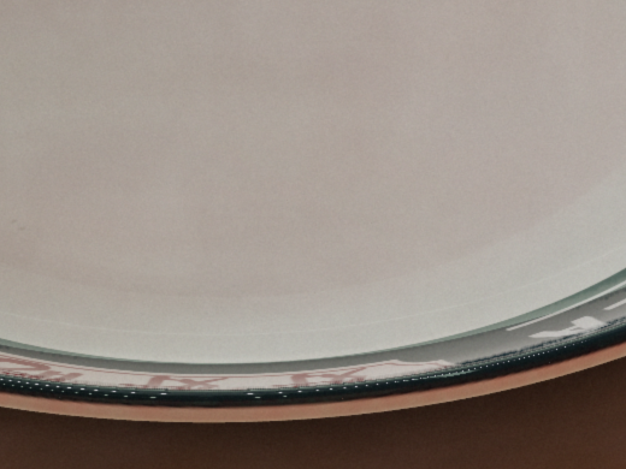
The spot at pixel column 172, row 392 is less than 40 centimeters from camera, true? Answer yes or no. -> no
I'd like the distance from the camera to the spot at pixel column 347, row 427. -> 55.5 centimeters
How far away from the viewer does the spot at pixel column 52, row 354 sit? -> 55.2 centimeters
